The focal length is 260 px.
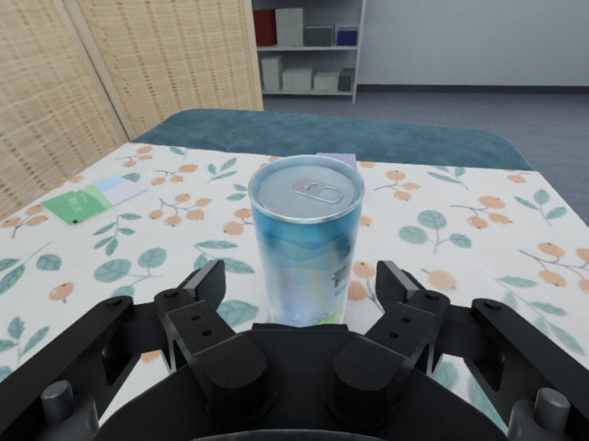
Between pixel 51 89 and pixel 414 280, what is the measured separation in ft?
2.748

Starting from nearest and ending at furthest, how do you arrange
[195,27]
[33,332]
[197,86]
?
[33,332], [195,27], [197,86]

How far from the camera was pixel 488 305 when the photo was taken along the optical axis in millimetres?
90

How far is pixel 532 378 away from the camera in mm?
65

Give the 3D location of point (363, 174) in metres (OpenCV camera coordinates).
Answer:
(0.106, -0.072, 0.399)

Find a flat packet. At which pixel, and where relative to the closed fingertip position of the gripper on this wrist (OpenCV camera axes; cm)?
(74, 202), offset (-31.3, -5.6, 21.3)

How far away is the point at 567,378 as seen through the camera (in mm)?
60

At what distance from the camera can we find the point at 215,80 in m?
0.900

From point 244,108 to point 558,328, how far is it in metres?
1.049

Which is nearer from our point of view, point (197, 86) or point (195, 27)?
point (195, 27)

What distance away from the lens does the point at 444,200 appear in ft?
1.125

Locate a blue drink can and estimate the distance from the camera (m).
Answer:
(296, 272), 0.124 m

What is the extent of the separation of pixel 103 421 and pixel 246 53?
1041mm

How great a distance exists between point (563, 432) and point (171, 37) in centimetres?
101.8

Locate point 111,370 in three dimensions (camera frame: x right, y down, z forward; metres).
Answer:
(-0.063, 0.052, 0.089)

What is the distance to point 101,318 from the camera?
0.280 feet

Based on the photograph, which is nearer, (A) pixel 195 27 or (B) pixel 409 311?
(B) pixel 409 311

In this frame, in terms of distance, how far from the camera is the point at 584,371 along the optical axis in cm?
6.2

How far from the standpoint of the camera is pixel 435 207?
333 millimetres
